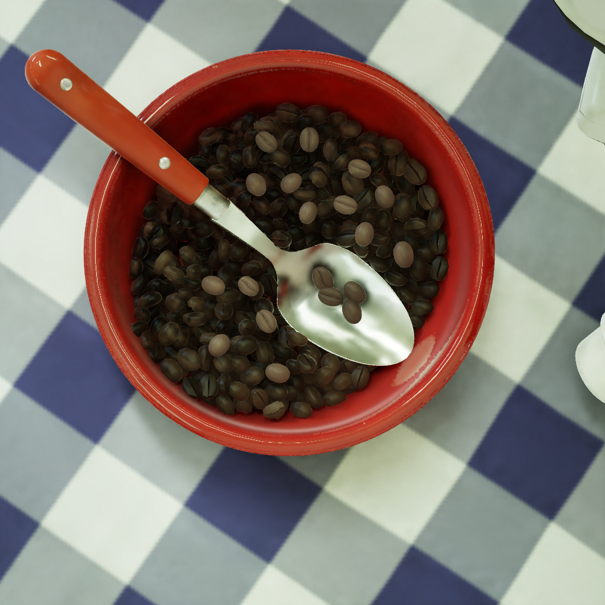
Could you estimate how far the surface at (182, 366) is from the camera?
884 mm
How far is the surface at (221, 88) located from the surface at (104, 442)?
155 mm
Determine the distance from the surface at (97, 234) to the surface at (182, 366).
65 mm
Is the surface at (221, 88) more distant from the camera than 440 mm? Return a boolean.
true
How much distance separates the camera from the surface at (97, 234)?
865 mm
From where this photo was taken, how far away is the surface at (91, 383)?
913 mm
